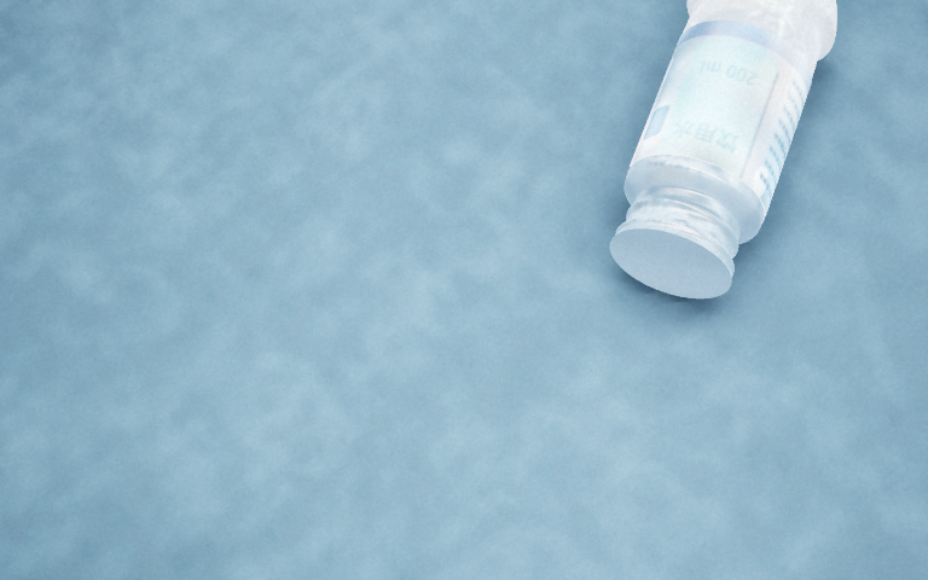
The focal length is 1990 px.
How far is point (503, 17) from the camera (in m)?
0.782
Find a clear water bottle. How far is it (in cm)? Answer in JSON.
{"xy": [759, 98], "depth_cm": 69.5}
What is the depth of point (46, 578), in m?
0.688
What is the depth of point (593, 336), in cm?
71.3
